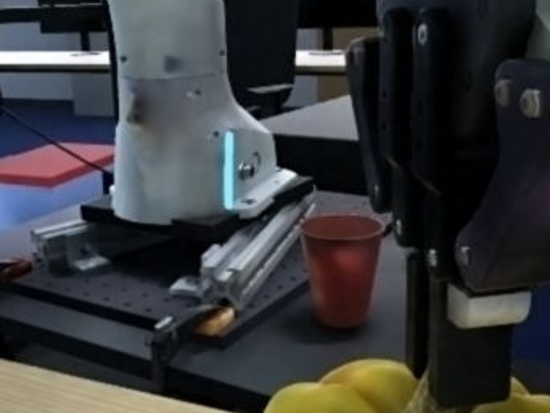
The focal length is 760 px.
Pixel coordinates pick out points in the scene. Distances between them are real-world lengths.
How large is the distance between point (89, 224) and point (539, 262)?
2.233ft

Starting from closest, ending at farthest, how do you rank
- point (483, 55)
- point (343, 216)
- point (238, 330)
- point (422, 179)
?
point (483, 55)
point (422, 179)
point (238, 330)
point (343, 216)

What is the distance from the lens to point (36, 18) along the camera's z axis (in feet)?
3.560

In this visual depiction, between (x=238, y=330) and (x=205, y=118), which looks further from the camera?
(x=205, y=118)

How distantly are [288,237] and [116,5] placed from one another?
300 mm

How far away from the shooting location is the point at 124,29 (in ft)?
2.315

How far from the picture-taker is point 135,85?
717mm

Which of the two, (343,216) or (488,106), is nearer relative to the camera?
(488,106)

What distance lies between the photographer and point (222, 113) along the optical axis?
74.6cm

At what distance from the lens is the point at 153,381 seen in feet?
1.880

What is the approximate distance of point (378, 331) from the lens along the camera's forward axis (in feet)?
2.155

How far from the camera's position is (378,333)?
2.145ft

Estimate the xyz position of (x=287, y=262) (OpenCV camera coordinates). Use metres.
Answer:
(0.012, 0.058, 0.788)

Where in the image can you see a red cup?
[336,286]

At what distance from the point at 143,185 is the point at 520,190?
610 millimetres

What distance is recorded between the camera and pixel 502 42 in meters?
0.158

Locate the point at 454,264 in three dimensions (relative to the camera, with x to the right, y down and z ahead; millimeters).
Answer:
(45, 14, 192)

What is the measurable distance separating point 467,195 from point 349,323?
1.556 feet
